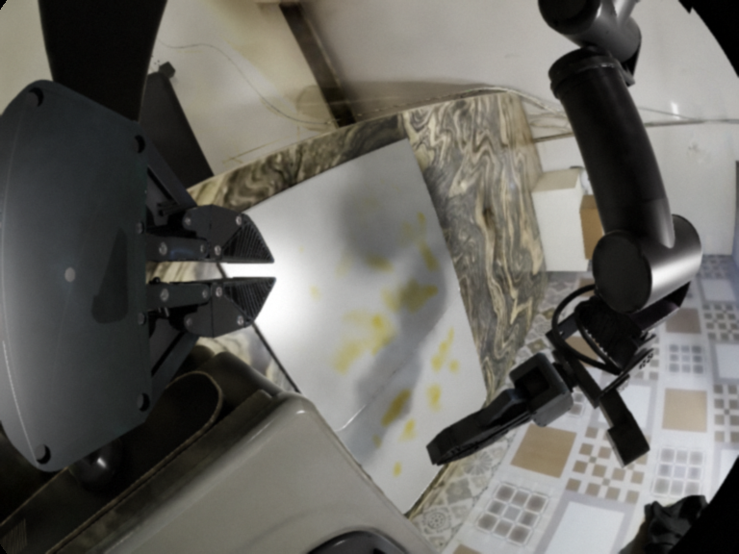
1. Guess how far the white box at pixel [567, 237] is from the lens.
Approximately 84.2 centimeters.
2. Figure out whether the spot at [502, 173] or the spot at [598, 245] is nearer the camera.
The spot at [598, 245], I think.
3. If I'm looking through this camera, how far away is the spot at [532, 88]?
Roughly 81.4 centimeters.
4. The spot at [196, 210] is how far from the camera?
I'd say 11.1 centimeters.
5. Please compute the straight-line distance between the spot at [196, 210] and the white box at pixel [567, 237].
About 100.7 centimeters, straight-line.
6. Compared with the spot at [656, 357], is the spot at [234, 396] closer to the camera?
Yes.
